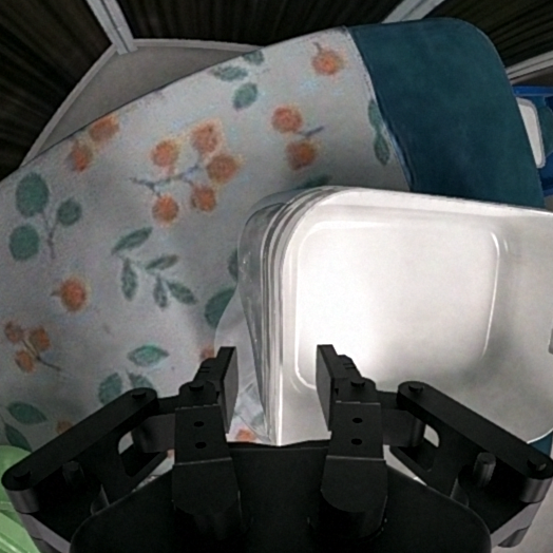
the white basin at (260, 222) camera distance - 17 centimeters.
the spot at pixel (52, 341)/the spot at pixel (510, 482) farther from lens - The spot at pixel (52, 341).
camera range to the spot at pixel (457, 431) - 8 centimeters.
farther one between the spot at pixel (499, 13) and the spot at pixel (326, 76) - The spot at pixel (499, 13).
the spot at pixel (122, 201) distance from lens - 25 centimeters.
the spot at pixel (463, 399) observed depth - 26 centimeters.
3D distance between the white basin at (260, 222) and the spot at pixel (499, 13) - 77 centimeters.
